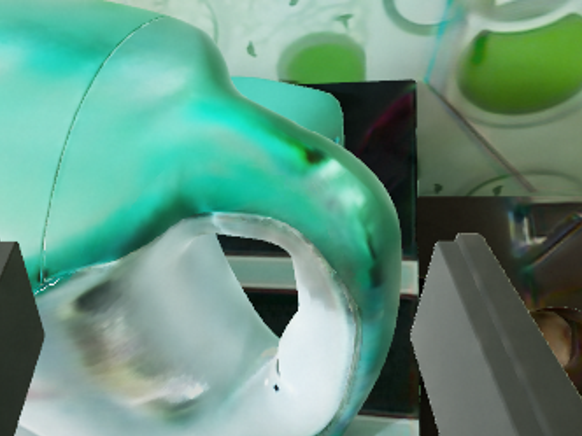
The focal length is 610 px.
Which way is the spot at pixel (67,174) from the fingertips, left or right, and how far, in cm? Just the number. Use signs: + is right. -3.3
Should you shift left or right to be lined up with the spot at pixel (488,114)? right
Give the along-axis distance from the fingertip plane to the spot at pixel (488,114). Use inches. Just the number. 13.6
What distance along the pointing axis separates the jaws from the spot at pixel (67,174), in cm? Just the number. 3.1
